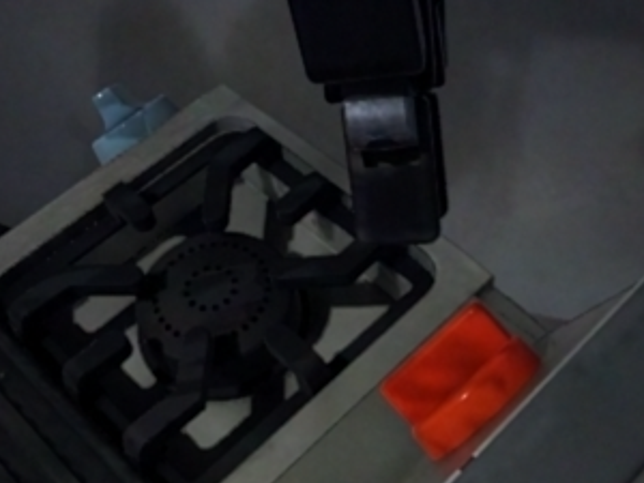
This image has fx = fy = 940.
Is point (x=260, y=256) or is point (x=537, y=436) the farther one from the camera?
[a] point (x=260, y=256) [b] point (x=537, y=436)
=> a
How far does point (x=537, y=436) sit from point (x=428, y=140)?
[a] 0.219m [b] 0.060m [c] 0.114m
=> c
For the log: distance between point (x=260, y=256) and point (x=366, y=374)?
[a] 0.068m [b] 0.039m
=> a
